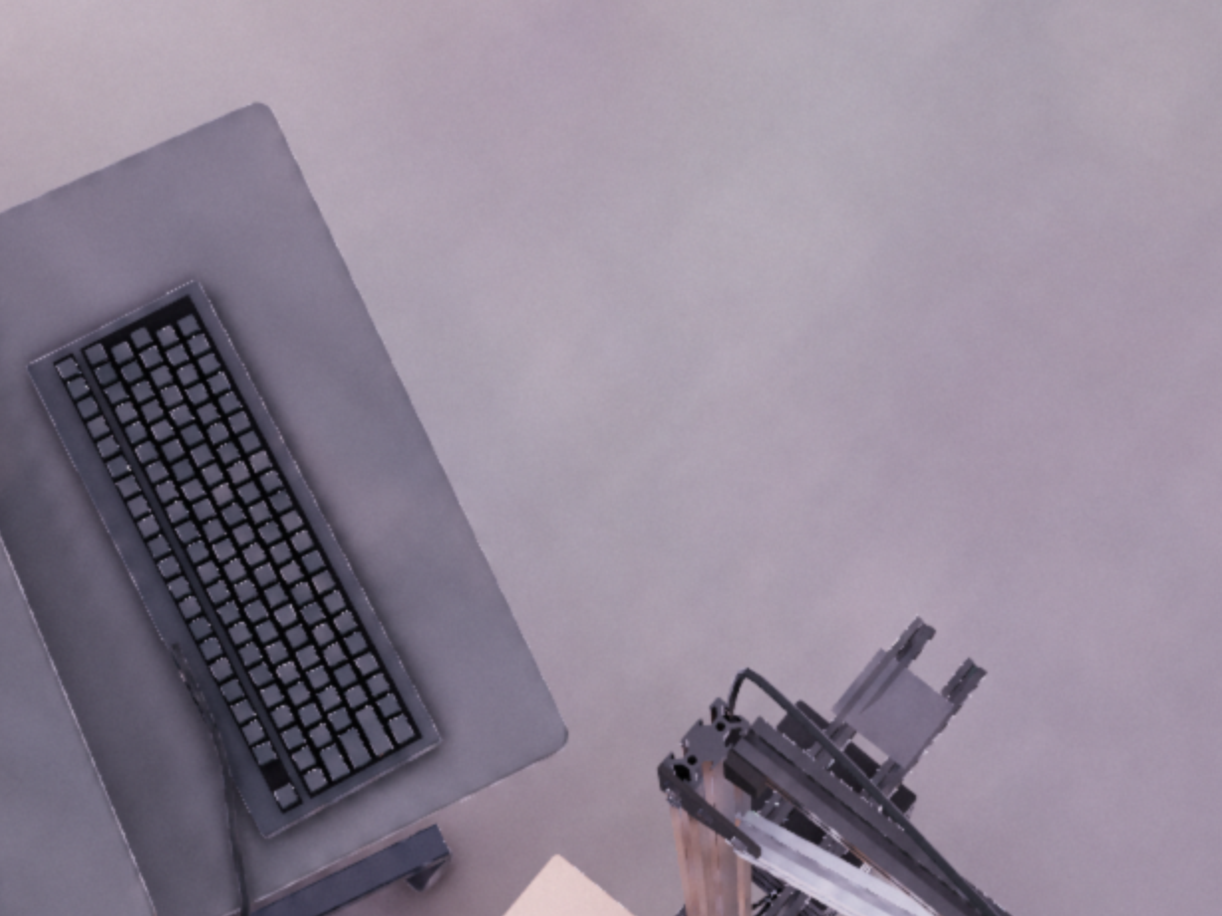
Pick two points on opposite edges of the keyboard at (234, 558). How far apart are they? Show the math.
Real span ≈ 44.0 cm
Edge pixels: (114, 320), (353, 791)
Apparent span = √((353 − 114)² + (791 − 320)²) = 528 px
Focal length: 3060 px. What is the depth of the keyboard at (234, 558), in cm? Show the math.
Distance from the camera = focal length × real span / apparent span = 3060 × 44.0 / 528 = 255.0 cm
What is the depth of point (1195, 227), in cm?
356.1
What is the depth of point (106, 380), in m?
2.493
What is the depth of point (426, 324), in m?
3.481
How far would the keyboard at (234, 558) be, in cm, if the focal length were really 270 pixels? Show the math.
Distance from the camera = focal length × real span / apparent span = 270 × 44.0 / 528 = 22.5 cm
